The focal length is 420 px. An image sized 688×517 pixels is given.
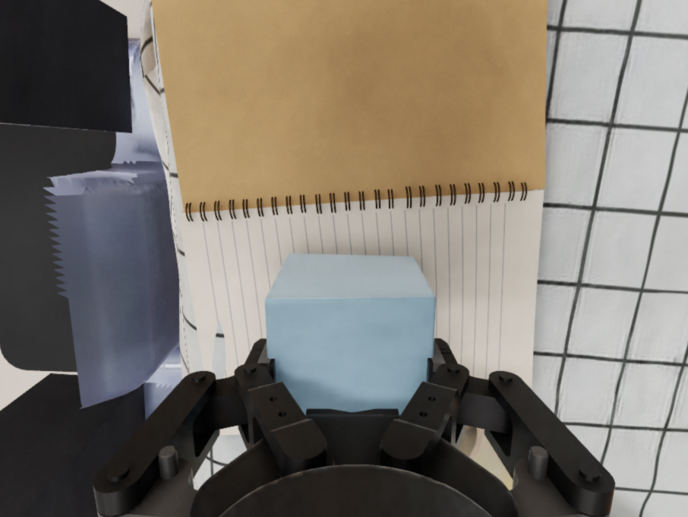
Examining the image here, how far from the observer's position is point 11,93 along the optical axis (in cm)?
35.3

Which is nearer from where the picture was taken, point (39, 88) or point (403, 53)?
point (403, 53)

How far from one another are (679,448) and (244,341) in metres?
0.300

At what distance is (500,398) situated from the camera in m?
0.149

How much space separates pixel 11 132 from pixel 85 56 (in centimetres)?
46.5

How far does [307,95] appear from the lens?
22.7 cm

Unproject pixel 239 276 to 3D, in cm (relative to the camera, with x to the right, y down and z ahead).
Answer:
(-6.3, 1.1, 25.3)

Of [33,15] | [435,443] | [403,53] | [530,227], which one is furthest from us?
[33,15]

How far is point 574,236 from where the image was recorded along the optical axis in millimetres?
252

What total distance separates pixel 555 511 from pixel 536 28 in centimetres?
22.0

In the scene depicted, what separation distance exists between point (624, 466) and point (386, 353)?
23.0 cm

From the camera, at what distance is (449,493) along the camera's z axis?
0.080m

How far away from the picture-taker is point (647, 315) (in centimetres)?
26.2

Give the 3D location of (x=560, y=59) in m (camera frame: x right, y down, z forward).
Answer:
(0.118, -0.109, 0.227)

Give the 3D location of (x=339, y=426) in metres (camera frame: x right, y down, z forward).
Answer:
(-0.002, 0.053, 0.134)

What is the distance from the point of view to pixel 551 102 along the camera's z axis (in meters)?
0.232

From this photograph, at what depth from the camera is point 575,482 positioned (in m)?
0.110

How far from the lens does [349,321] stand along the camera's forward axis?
0.171 metres

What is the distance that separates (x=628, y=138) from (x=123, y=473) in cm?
28.3

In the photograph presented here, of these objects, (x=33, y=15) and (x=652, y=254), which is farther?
(x=33, y=15)

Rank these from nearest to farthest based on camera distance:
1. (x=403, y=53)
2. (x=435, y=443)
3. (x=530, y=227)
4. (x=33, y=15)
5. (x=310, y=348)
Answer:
(x=435, y=443), (x=310, y=348), (x=403, y=53), (x=530, y=227), (x=33, y=15)

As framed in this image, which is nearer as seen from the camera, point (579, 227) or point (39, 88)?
point (579, 227)

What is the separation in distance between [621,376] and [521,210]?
0.439ft
